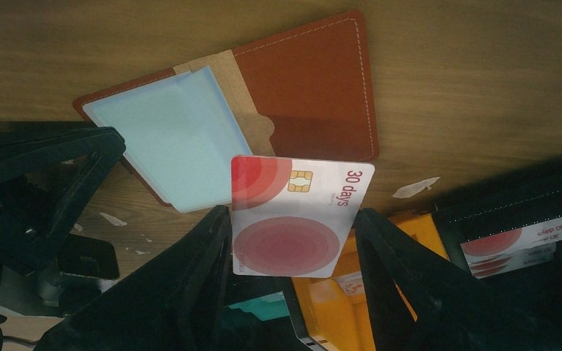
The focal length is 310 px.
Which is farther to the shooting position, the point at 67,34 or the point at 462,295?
the point at 67,34

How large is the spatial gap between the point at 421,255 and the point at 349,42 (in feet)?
0.383

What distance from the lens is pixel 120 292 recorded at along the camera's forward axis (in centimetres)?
7.6

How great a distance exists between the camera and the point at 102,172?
0.177 meters

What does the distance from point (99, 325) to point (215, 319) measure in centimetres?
5.5

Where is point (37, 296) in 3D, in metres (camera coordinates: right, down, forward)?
(-0.156, 0.078, 0.201)

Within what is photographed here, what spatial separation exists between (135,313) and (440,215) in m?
0.221

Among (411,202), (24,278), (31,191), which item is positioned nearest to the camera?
(31,191)

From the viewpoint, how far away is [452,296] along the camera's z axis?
75mm

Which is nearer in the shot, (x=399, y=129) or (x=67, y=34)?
(x=67, y=34)

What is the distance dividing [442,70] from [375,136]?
5.4 centimetres

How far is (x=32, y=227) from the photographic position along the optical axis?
0.527 feet

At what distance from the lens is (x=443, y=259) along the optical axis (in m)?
0.092

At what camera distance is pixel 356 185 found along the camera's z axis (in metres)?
0.124

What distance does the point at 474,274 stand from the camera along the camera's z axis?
336mm

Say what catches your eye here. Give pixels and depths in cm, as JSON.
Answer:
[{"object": "red white card", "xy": [283, 234], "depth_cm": 14.6}]

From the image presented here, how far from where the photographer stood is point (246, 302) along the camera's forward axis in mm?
347

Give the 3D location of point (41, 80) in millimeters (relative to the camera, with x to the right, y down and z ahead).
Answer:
(-135, -53, 177)
